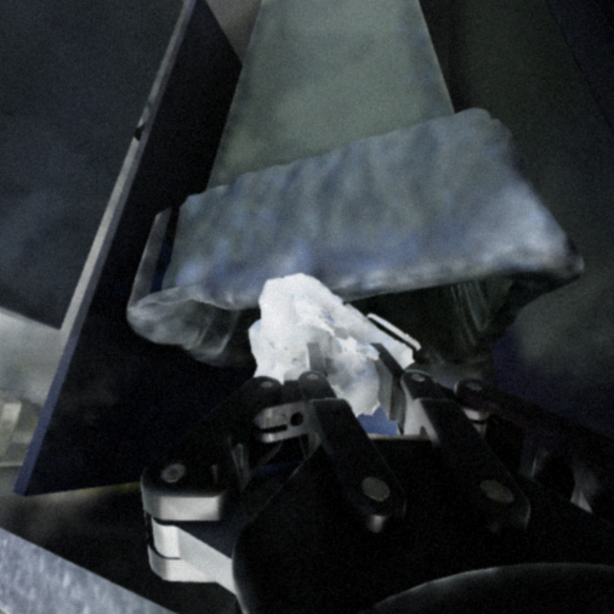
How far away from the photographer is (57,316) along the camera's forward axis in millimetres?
269

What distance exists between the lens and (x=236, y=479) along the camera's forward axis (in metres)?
0.074

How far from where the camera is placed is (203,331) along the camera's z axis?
391 millimetres

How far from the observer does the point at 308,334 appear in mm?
180

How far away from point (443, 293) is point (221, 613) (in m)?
0.504

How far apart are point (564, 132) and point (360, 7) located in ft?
1.080

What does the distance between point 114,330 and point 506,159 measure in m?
0.396

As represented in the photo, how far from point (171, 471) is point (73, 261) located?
305 millimetres

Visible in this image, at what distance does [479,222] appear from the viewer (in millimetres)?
200

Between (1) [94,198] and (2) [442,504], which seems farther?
(1) [94,198]

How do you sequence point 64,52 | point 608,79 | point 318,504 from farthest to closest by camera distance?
1. point 64,52
2. point 608,79
3. point 318,504

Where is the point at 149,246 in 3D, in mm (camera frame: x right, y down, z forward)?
(-177, -68, 318)

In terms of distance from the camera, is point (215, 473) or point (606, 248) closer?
point (215, 473)

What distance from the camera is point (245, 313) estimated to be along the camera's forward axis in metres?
0.447

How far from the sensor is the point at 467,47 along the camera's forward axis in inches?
18.80

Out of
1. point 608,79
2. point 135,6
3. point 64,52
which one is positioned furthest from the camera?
point 135,6

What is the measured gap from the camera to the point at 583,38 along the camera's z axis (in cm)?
19.7

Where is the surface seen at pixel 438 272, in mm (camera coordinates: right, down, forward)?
(79, -23, 200)

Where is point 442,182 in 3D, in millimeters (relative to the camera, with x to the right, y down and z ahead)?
(89, -86, 215)

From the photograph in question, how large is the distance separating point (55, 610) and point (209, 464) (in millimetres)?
179

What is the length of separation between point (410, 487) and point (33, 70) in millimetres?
385

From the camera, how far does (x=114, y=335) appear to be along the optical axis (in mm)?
328

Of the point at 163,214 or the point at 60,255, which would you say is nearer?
the point at 60,255
